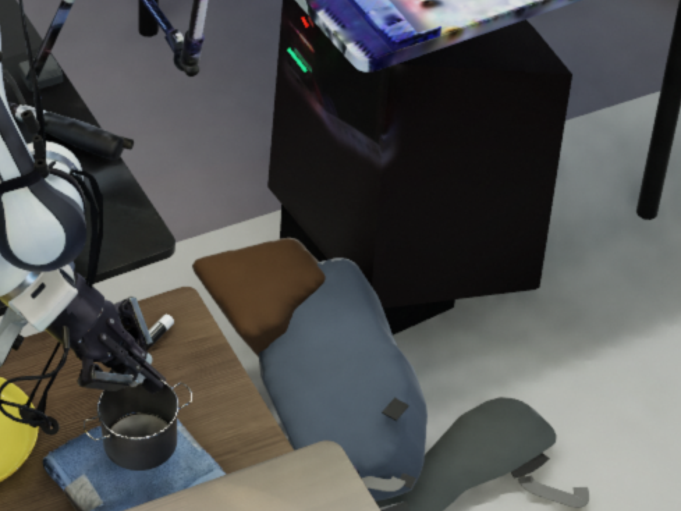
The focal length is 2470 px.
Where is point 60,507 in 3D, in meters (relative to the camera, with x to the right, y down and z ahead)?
(-0.333, 0.300, 2.920)

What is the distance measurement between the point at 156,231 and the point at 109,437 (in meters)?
0.411

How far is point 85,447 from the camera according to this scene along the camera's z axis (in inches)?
116.21

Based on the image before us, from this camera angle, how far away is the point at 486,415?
3.879 meters

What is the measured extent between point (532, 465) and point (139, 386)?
43.01 inches

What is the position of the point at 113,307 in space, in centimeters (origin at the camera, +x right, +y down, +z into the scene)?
(-26.6, 6.0, 287.9)

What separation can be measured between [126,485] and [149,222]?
42.8cm

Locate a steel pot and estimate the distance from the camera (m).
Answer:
(135, 433), 2.929 m

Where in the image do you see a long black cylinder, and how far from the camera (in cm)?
(82,132), 326.7 cm

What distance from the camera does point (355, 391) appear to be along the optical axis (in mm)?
3645

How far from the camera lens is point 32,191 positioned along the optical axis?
8.667 feet

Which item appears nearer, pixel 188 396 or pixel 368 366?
pixel 188 396

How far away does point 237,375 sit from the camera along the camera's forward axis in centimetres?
307.8

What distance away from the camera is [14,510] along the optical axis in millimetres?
2913

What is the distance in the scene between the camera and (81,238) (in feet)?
8.795

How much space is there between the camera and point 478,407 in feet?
12.815

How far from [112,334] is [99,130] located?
0.484 metres

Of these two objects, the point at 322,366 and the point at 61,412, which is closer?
the point at 61,412

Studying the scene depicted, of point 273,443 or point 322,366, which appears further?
point 322,366
